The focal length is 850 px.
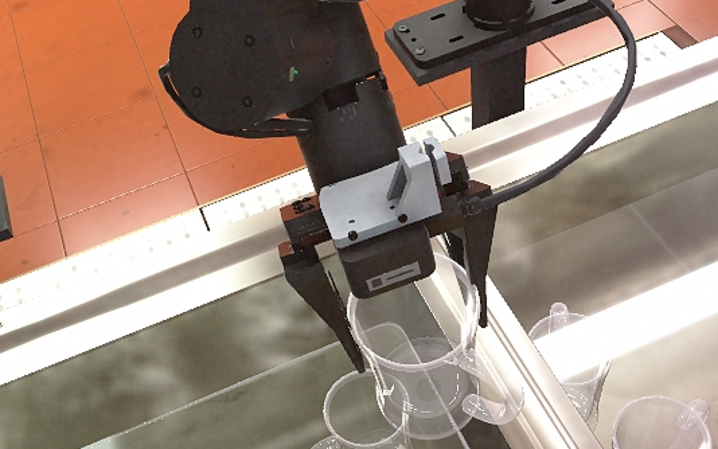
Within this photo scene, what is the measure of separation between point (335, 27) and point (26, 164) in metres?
1.787

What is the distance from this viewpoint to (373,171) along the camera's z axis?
441 mm

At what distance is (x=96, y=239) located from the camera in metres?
1.843

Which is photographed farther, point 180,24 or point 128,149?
point 128,149

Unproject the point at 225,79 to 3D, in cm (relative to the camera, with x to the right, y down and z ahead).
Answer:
(-5.9, -6.4, 37.6)

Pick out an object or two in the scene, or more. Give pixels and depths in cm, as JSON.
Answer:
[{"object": "sink basin", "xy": [229, 344], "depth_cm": 70.7}, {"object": "clear mug", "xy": [426, 354], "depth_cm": 56.8}]

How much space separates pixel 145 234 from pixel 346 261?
1520mm

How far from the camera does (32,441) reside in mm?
695

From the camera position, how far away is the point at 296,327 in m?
0.726

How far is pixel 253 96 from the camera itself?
0.373 meters

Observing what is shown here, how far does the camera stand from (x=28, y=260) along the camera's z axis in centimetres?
183.0

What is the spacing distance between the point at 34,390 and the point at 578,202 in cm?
48.6

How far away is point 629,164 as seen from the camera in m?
0.751

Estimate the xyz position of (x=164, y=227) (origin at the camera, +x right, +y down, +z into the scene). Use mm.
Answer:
(-422, 7, 1836)

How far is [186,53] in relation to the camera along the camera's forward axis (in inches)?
14.96

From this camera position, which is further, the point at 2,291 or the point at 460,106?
the point at 460,106

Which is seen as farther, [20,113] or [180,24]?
[20,113]

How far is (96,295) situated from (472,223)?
0.352m
